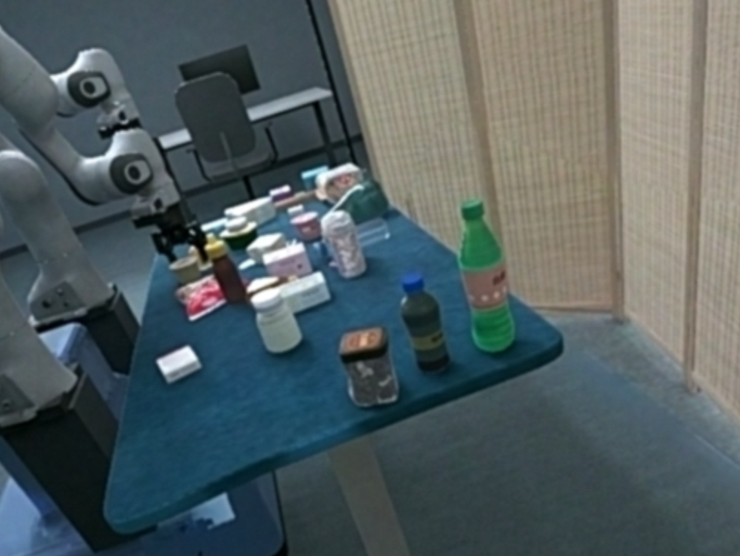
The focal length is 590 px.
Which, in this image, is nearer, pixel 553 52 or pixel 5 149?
pixel 5 149

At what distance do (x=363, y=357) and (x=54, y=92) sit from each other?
2.968ft

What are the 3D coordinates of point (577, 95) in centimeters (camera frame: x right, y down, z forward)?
(67.4, -55.7, 203.9)

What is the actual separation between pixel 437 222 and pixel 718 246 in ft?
4.017

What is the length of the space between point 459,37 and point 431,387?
1.661 m

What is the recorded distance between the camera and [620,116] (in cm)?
196.3

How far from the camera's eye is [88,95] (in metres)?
1.682

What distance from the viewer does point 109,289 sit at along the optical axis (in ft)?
5.282

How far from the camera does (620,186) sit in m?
2.052

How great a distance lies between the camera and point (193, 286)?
4.728ft

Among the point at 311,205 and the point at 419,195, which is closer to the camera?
the point at 311,205

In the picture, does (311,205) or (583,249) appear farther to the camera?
(583,249)

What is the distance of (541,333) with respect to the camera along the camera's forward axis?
0.891 metres

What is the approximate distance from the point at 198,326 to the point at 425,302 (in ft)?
2.131

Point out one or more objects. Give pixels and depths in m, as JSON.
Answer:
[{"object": "cola bottle", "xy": [430, 324], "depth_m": 0.833}, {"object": "jar", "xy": [361, 381], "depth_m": 0.814}, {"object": "green soda bottle", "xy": [489, 317], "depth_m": 0.851}]

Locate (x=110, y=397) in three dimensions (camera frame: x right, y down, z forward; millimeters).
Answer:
(-621, 299, 1403)

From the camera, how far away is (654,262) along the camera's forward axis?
6.204 ft

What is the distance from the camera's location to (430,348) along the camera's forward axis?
0.849 m
